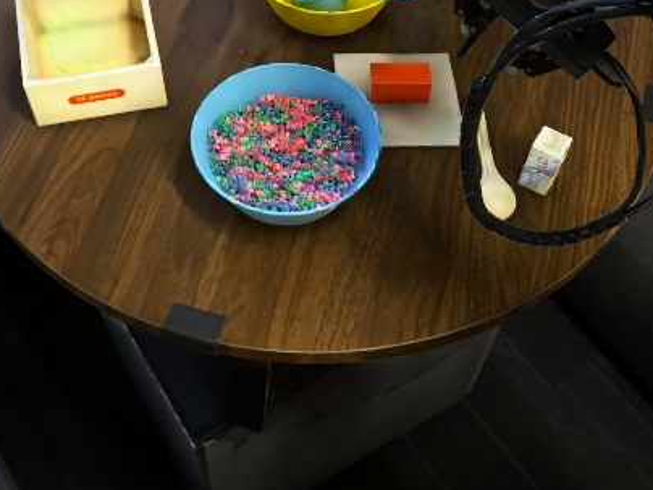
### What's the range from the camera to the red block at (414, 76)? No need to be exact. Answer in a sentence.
The estimated depth of the red block at (414, 76) from the camera is 97 cm.

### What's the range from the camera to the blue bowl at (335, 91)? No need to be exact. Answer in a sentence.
The estimated depth of the blue bowl at (335, 91) from the camera is 93 cm.

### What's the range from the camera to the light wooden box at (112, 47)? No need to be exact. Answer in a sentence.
The estimated depth of the light wooden box at (112, 47) from the camera is 101 cm.

